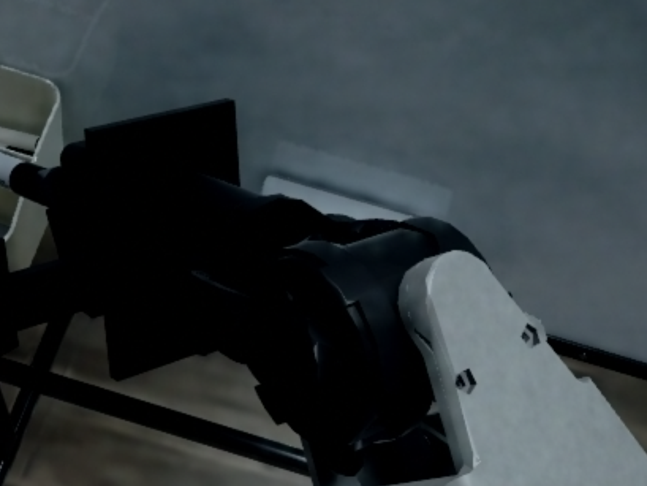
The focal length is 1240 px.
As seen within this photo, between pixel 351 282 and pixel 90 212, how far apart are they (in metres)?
0.149

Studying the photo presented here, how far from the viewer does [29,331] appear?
66.52 inches

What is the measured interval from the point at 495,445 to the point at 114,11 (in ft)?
1.247

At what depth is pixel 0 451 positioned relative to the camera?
4.835ft

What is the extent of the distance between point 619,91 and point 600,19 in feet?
0.169

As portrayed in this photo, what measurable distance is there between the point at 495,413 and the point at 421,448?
0.293 ft

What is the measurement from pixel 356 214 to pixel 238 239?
323mm

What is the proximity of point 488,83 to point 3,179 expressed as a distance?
0.792ft

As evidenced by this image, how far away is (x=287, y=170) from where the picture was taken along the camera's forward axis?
2.450ft

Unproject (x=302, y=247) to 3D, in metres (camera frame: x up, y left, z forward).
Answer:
(-0.001, 0.006, 0.379)

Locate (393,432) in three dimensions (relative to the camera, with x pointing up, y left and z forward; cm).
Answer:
(-5.9, -2.2, 38.8)

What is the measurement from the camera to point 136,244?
1.508 ft

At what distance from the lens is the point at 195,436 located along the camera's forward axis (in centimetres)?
123.8

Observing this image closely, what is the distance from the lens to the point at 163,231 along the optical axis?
1.474 feet

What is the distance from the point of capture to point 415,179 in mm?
718

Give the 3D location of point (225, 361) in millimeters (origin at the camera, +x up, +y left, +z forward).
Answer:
(-164, 135, 1703)

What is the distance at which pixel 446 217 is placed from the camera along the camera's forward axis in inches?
29.37

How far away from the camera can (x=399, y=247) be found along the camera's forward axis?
39.1 cm
